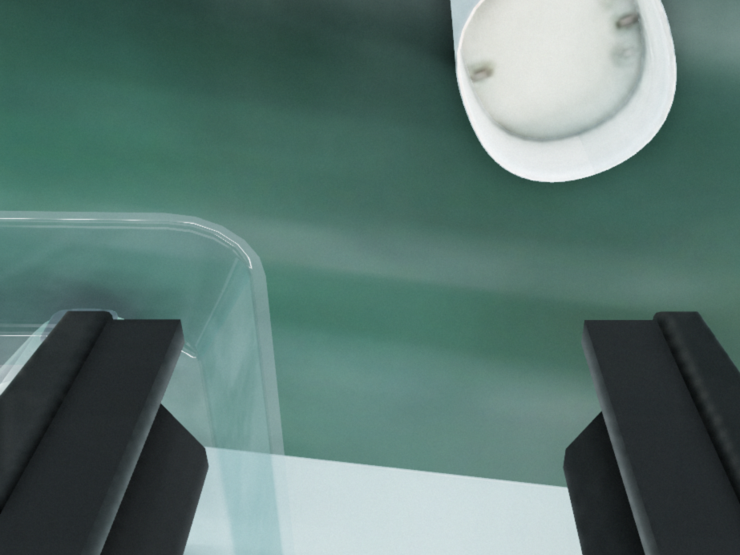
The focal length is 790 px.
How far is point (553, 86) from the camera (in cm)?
11.5
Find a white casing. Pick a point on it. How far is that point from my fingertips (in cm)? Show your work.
Where the fingertips would meet: pixel (384, 389), depth: about 8.9 cm
White casing: pixel (569, 50), depth: about 11.2 cm
Forward = object depth - fingertip depth = 11.2 - 8.9 = 2.3 cm
Right of the fingertips: about 2.6 cm
Down from the fingertips: about -4.5 cm
Straight-line distance = sqrt(forward^2 + right^2 + down^2) = sqrt(2.3^2 + 2.6^2 + (-4.5)^2) = 5.7 cm
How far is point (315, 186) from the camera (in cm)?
14.9
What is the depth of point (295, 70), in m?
0.137
